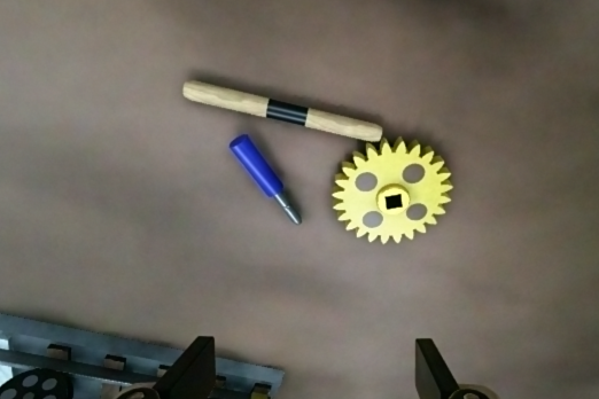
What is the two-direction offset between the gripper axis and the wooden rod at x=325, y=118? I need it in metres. right: 0.002, up: 0.112
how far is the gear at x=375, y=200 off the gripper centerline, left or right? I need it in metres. right: 0.033
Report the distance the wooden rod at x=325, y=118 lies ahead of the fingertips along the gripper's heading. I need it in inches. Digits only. 1.3
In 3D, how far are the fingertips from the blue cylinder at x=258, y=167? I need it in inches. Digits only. 4.0
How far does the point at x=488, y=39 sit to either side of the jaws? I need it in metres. right: 0.089
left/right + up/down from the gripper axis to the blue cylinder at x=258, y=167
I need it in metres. left: 0.038, up: 0.085
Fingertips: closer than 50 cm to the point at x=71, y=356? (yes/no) yes
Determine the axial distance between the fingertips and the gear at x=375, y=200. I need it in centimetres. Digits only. 5.7
